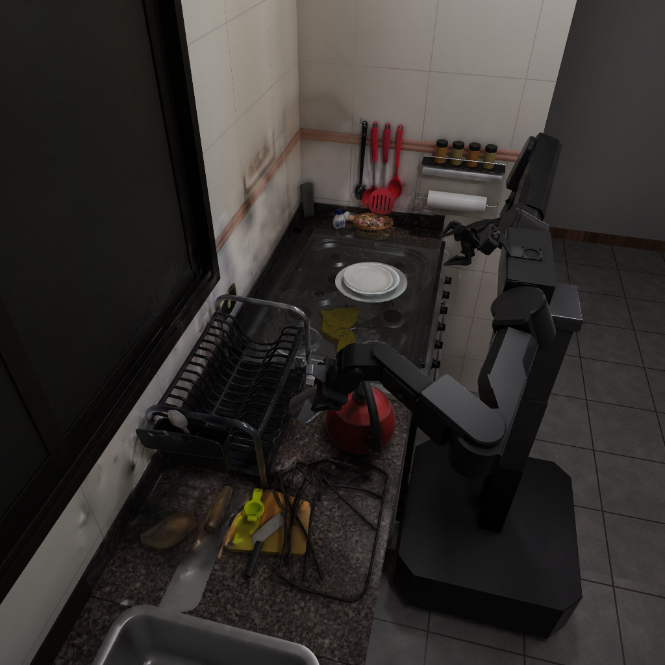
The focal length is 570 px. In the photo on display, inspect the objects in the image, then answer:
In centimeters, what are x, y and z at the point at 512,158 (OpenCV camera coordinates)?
(67.1, -65.2, 213.4)

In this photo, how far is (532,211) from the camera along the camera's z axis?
159.7 centimetres

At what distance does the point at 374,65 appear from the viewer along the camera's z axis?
6.739 ft

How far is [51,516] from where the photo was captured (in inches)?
40.80

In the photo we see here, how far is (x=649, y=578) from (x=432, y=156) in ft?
5.886

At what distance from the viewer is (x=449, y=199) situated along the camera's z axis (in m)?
2.220

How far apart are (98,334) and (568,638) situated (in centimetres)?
187.3

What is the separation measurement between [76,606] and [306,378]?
0.815m

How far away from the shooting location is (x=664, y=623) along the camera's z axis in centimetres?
203.7

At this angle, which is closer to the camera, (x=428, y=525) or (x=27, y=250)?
(x=27, y=250)

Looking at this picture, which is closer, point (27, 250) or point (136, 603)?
point (27, 250)

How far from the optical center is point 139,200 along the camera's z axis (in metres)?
1.255

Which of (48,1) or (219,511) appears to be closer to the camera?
(48,1)

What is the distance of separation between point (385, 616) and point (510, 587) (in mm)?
466

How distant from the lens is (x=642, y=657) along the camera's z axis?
1949 mm

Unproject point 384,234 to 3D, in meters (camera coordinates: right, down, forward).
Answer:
(0.208, -0.396, 2.298)

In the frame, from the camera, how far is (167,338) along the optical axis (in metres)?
1.407

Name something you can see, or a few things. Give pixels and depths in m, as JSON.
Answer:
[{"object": "stove grate", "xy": [292, 517], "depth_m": 1.331}, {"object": "red rounded container", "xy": [360, 443], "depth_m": 1.465}, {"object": "black dish rack", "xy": [217, 430], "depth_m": 1.268}, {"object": "chopping knife", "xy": [255, 554], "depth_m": 1.261}]
